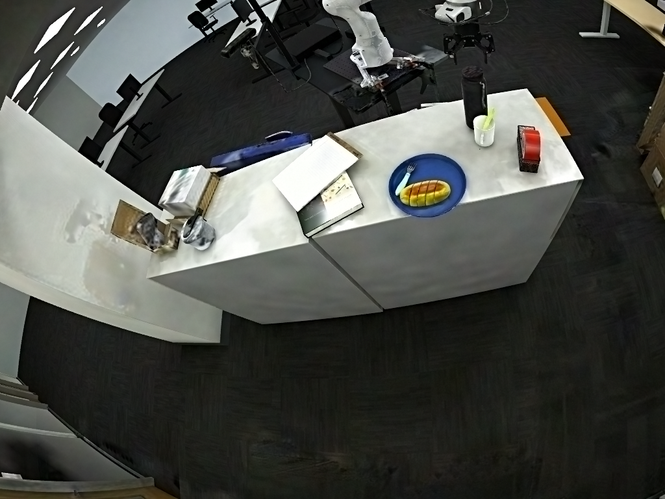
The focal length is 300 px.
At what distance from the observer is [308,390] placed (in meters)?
1.821

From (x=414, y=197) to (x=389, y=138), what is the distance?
308mm

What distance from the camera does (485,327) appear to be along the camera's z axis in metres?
1.563

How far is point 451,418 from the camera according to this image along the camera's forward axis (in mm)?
1424

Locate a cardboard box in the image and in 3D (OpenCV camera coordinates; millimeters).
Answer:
[127,229], at (-953, -92, 1163)

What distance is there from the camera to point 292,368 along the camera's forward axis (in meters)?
1.929

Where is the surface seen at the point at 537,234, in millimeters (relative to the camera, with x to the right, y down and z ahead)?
(820, -61, 1002)

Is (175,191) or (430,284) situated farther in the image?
(430,284)

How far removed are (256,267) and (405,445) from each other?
1329 millimetres

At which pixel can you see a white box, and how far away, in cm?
(194, 184), 121.0 cm

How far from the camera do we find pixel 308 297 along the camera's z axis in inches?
60.64

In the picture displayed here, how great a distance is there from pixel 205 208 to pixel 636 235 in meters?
2.658

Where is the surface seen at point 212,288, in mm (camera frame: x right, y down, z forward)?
(-603, 197, 1406)

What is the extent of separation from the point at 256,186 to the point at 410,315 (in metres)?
1.194

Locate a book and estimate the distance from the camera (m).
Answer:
(338,191), 0.976 m

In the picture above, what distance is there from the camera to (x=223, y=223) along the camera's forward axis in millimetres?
1190

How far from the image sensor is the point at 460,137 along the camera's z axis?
2.995 ft

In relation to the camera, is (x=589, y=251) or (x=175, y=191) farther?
(x=589, y=251)

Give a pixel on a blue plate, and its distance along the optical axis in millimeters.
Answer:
(449, 175), 869 millimeters

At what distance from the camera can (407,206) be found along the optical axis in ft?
2.895
